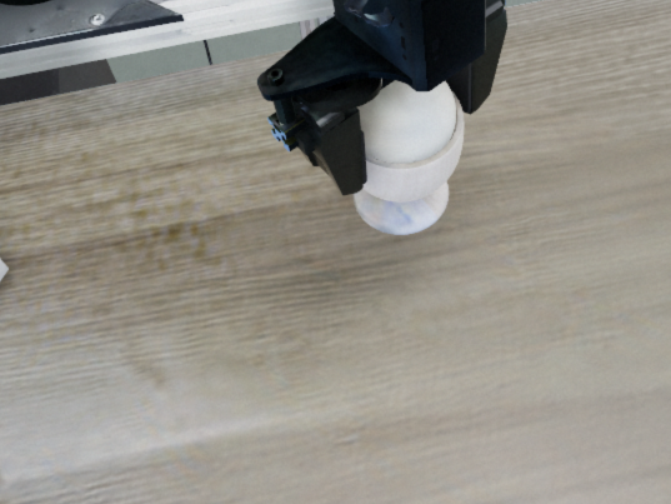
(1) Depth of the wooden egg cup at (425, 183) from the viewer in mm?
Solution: 325 mm
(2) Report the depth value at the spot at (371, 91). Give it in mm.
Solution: 276 mm
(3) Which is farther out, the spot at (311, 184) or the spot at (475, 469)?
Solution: the spot at (311, 184)
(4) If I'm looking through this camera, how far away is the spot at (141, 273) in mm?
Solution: 450 mm
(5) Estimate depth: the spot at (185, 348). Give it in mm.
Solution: 427 mm
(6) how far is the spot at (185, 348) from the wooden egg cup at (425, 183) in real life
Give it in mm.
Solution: 168 mm
